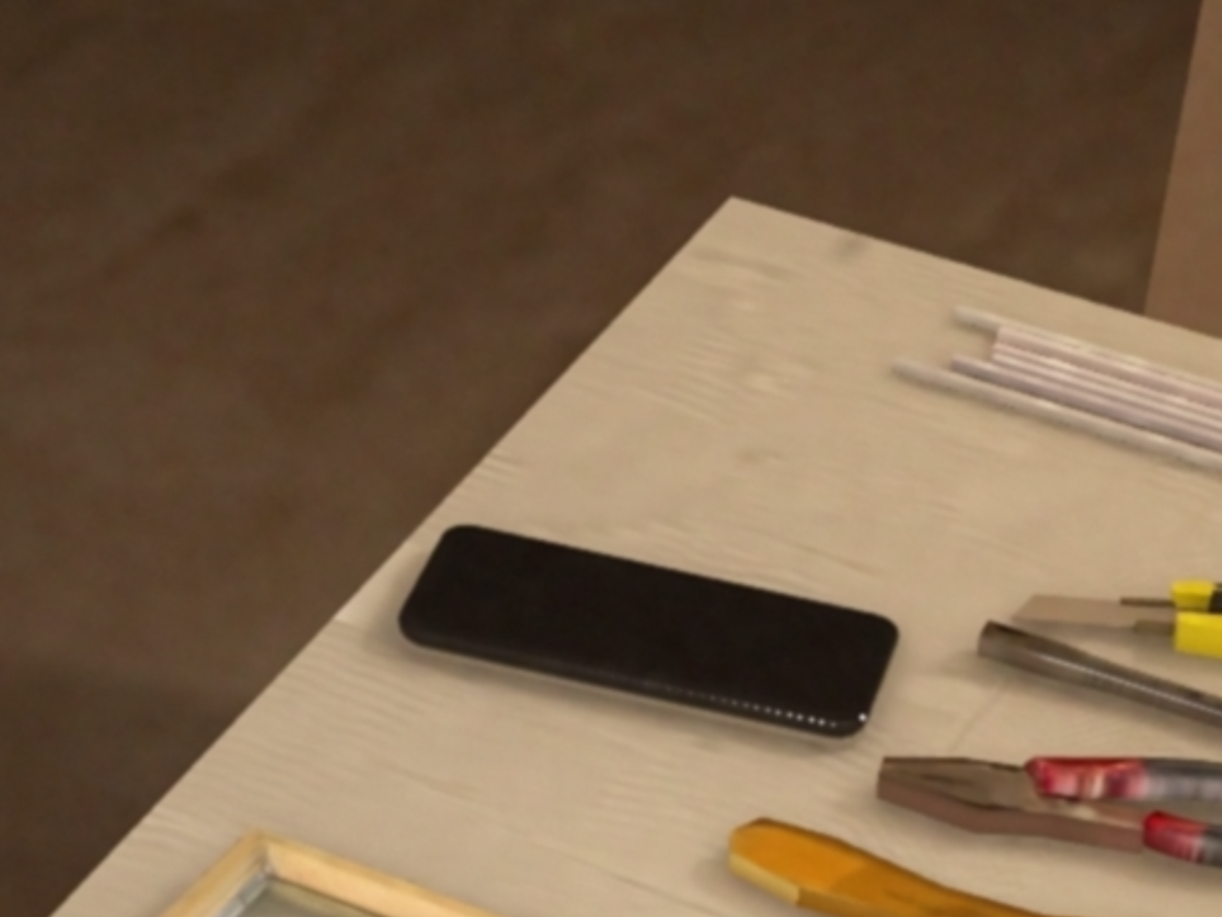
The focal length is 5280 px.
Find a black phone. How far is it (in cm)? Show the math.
Location: (591, 639)
Edge pixels: (416, 582), (883, 685)
Apparent size = √((883 - 416)² + (685 - 582)²) = 478 px
Real size ≈ 17.0 cm
Distance from the camera = focal length · real size / apparent size = 5280 · 17.0 / 478 = 187.8 cm
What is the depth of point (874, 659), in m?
1.855
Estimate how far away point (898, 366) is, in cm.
204.5
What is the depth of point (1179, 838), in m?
1.781
